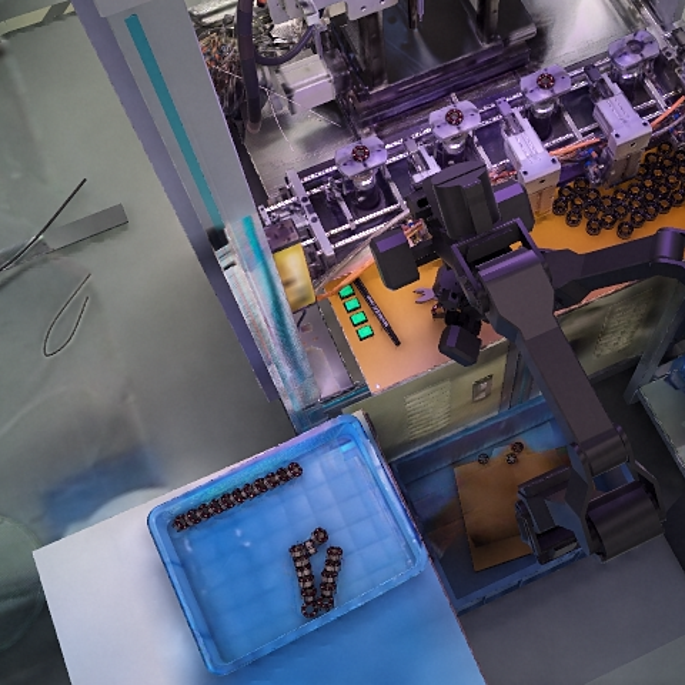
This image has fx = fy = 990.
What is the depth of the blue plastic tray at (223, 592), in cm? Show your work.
Physical size ≈ 38.3 cm
Edge pixels: (177, 597), (395, 488)
Apparent size = sqrt((395 - 177)^2 + (597 - 488)^2) = 244 px
Distance from the camera = focal length * physical size / apparent size = 990 * 38.3 / 244 = 155.4 cm
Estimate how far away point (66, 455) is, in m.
2.446
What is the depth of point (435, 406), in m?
2.029
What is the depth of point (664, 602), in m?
2.277
